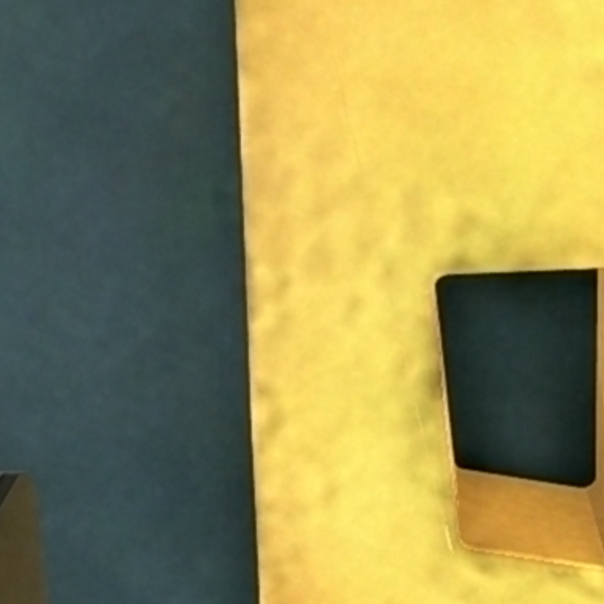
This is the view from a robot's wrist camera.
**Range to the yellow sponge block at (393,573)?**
0.161 meters

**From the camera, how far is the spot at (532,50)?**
0.139 meters

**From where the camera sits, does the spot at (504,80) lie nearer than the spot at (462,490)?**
yes

